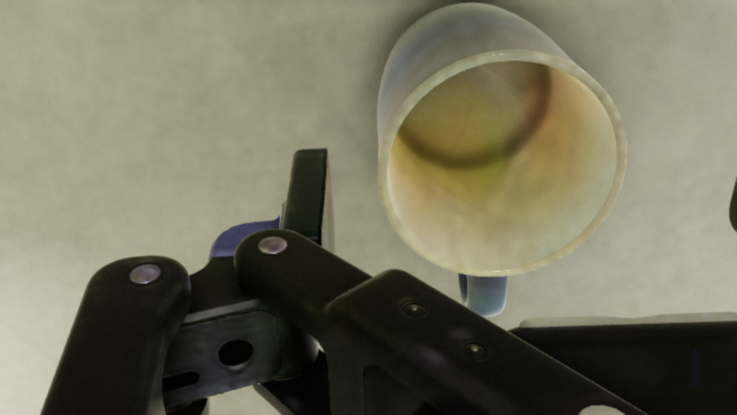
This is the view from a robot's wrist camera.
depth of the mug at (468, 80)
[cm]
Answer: 23.2 centimeters.
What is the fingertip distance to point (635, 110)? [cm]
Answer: 9.7 centimeters.
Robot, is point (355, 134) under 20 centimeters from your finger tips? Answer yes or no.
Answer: Yes.
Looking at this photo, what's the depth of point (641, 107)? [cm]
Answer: 24.6 centimeters.
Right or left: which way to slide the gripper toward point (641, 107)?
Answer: Right.
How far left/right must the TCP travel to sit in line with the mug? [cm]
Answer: Left: 0.2 centimeters.
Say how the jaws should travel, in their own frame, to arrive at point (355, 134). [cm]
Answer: Left: 3.8 centimeters, down: 2.7 centimeters, forward: 7.6 centimeters.
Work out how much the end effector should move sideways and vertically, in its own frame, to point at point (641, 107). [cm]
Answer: Right: 5.8 centimeters, down: 1.8 centimeters.
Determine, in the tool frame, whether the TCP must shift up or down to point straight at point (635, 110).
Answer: Down.
